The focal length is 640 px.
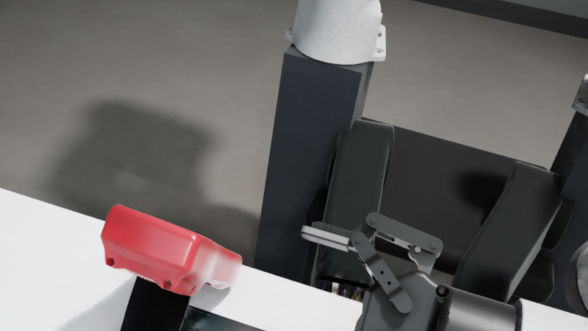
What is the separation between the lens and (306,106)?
1.145m

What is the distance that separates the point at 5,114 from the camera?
6.627ft

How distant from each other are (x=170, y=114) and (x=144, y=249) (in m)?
1.742

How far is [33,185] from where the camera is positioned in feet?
5.742

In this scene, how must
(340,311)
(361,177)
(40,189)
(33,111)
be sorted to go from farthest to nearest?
(33,111) > (40,189) > (361,177) > (340,311)

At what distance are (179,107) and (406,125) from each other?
2.684ft

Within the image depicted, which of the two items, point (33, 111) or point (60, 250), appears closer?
point (60, 250)

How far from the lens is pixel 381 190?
1.051m

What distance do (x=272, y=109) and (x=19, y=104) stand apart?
875 mm

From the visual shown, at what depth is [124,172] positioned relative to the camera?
1.863 metres

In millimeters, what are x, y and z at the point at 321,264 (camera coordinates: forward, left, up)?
(910, -38, -140)

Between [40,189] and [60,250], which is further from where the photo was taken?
[40,189]

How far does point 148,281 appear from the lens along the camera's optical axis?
539 millimetres

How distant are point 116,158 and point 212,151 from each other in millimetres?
301

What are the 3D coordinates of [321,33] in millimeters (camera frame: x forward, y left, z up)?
(1076, -47, 223)

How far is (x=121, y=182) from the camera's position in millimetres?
1820

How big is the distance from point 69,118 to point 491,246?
152.0 cm

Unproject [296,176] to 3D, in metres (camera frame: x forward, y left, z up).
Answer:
(1.233, -0.004, -0.021)

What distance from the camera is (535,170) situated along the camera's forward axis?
3.698ft

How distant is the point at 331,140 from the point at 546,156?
1379 millimetres

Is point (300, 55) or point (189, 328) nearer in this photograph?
point (189, 328)

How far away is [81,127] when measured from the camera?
2021mm

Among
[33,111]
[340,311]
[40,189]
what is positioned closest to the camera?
[340,311]
